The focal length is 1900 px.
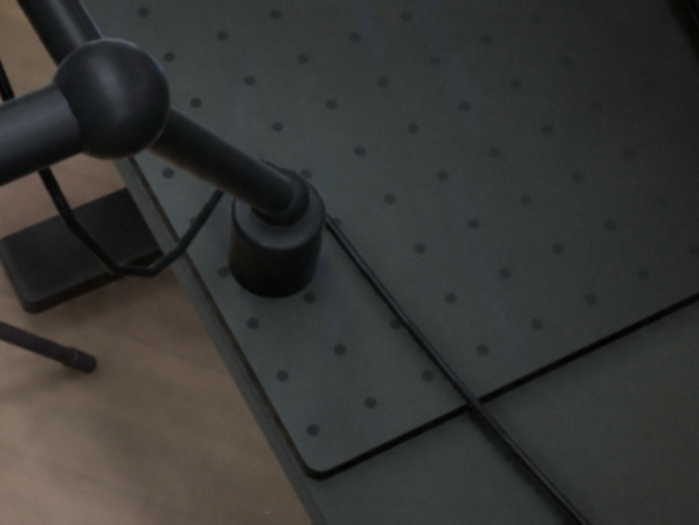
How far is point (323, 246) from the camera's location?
35.74 inches

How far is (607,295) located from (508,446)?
0.10 meters

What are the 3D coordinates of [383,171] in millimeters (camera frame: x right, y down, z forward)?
(17, -45, 929)

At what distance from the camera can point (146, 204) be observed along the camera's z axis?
928mm

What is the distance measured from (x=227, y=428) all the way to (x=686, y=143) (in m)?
0.85

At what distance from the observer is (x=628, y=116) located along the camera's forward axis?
0.95 m

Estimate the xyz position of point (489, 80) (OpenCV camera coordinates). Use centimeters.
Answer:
(7.1, -9.2, 95.9)

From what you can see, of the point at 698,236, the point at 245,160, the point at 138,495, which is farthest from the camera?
the point at 138,495

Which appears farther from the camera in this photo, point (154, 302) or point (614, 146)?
point (154, 302)

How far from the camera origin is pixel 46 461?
5.561ft

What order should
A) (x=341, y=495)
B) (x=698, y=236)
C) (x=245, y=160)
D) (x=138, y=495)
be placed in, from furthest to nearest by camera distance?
1. (x=138, y=495)
2. (x=698, y=236)
3. (x=341, y=495)
4. (x=245, y=160)

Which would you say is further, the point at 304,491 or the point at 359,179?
the point at 359,179

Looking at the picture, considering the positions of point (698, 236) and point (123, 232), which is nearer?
point (698, 236)

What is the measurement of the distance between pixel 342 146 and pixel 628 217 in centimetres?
14.4

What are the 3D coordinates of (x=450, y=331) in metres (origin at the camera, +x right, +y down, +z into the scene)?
(0.047, 0.032, 0.892)

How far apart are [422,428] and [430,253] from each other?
8.9cm

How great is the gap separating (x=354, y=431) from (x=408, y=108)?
17.6cm

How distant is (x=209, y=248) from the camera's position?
90.2 centimetres

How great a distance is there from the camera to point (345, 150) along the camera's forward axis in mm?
933

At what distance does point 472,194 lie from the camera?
3.042 ft

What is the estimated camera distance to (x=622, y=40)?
97.7cm

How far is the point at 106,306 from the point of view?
1770 millimetres

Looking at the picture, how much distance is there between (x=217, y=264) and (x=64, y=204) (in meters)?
0.21
